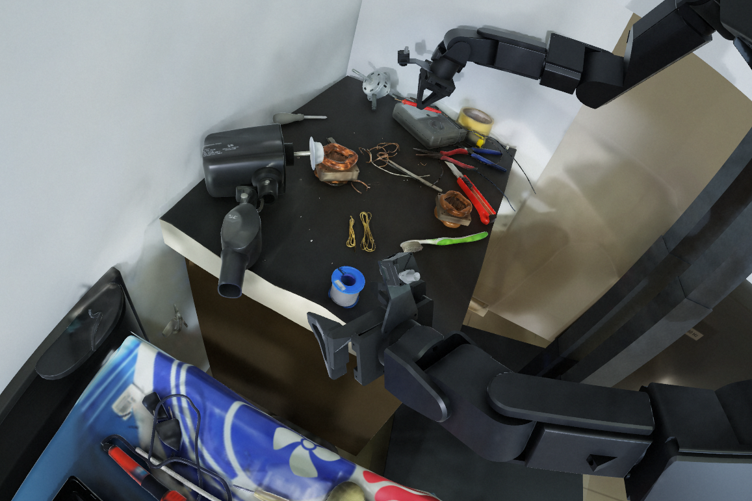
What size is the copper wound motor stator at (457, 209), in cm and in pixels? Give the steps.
Actual size ≈ 7.3 cm
Endpoints: (434, 208), (471, 210)
Size in pixels = √((471 - 434)² + (210 - 208)²) = 37 px
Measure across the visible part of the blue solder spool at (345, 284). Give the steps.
Actual size ≈ 5.9 cm
Endpoints: (338, 304), (353, 267)
Size in pixels = √((353 - 338)² + (304 - 267)²) = 40 px
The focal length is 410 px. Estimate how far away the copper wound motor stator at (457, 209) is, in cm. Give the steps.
Depth = focal length × actual size / size in pixels = 410 × 7.3 / 37 = 80.9 cm
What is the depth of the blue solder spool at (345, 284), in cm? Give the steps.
Depth = focal length × actual size / size in pixels = 410 × 5.9 / 40 = 60.5 cm
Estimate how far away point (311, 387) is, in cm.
90.8
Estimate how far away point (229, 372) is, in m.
1.082
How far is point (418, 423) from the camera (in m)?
1.013
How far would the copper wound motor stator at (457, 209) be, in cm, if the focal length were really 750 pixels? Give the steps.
Depth = focal length × actual size / size in pixels = 750 × 7.3 / 37 = 148.0 cm
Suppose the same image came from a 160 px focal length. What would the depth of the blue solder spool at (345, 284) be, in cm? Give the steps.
Depth = focal length × actual size / size in pixels = 160 × 5.9 / 40 = 23.6 cm
